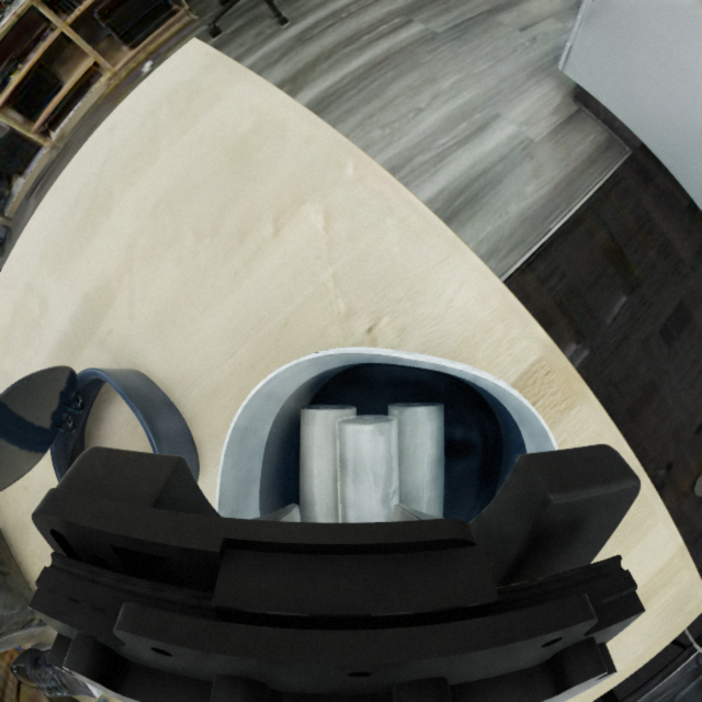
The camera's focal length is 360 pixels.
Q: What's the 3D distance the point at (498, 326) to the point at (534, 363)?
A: 3.3 cm or so.
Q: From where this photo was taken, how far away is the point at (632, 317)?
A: It's roughly 94.1 cm from the lens.
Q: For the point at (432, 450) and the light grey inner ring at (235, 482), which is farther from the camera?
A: The point at (432, 450) sits farther back.
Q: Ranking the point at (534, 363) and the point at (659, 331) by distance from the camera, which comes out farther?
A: The point at (659, 331) is the farther one.
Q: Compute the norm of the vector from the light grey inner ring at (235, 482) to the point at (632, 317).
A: Close to 127.3 cm.
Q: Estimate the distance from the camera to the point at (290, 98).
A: I'd estimate 25.2 cm.
